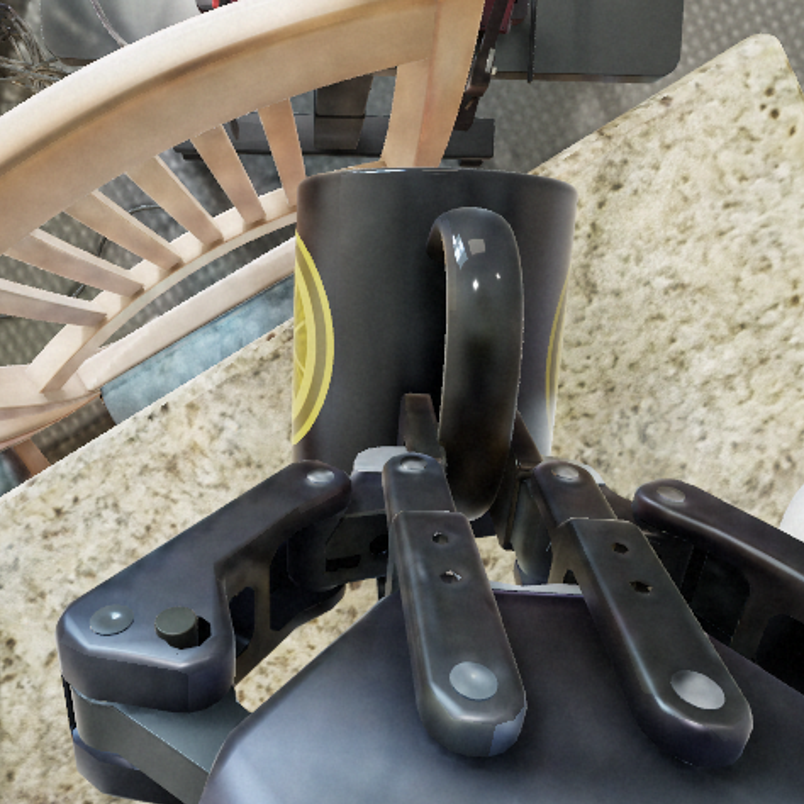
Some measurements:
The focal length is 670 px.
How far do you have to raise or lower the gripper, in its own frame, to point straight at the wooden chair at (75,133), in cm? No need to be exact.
Up by 6 cm.
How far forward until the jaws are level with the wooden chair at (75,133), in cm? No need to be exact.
Approximately 21 cm.
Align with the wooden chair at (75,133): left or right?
Left.
